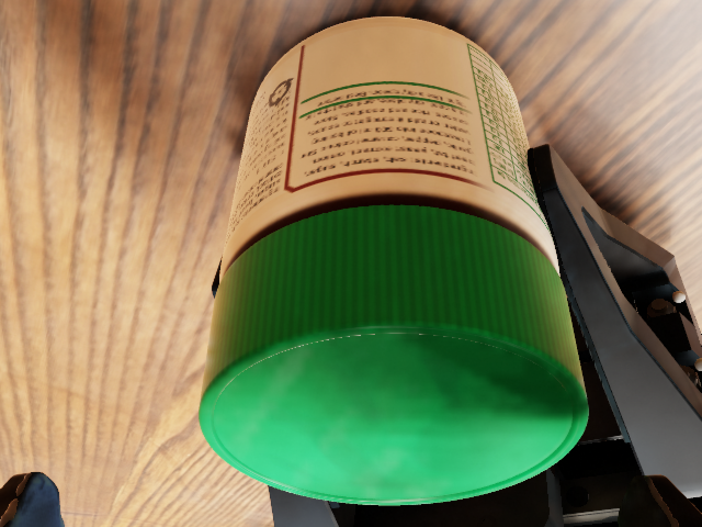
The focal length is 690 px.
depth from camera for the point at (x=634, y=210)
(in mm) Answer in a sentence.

The scene depth at the point at (x=634, y=210) is 197 millimetres.

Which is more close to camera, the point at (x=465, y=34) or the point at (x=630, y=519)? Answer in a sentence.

The nearer to the camera, of the point at (x=465, y=34) and the point at (x=630, y=519), is the point at (x=630, y=519).

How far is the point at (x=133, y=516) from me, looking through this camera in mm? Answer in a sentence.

From the lens, the point at (x=133, y=516) is about 393 millimetres away.

